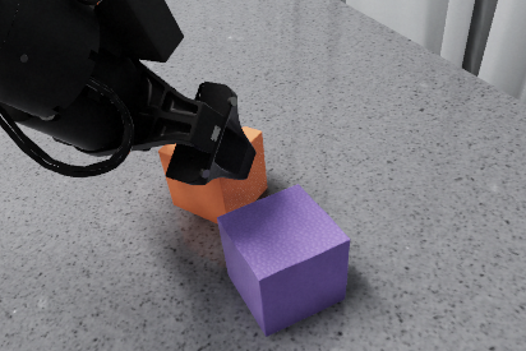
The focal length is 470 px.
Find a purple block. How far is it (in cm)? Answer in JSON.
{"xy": [262, 244], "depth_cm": 28.5}
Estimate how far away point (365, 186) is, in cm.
39.7
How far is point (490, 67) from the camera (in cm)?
48.0
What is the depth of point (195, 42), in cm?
64.2
